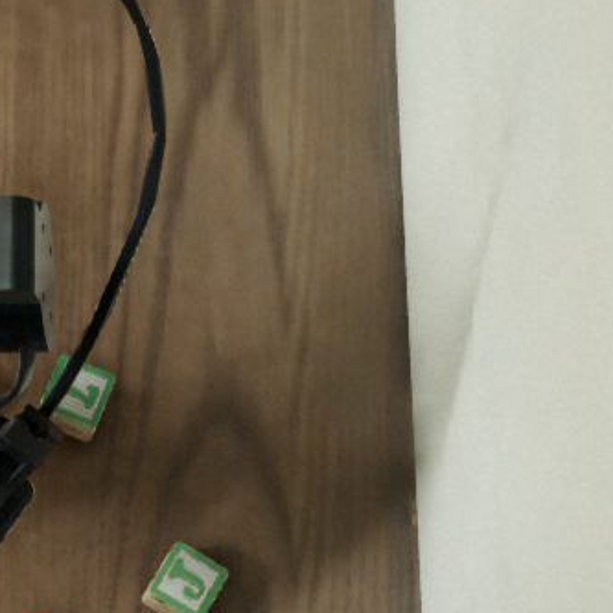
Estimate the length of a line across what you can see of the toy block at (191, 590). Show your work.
Real span ≈ 3.0 cm
Endpoints: (158, 570), (211, 602)
Apparent span = √((211 − 158)² + (602 − 570)²) = 62 px
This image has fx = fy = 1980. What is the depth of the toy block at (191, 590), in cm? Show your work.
Depth = focal length × real span / apparent span = 1980 × 3.0 / 62 = 95.8 cm
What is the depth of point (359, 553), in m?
1.012
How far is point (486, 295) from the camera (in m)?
0.912
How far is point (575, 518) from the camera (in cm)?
78.2
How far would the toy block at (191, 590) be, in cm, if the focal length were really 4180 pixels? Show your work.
Depth = focal length × real span / apparent span = 4180 × 3.0 / 62 = 202.3 cm
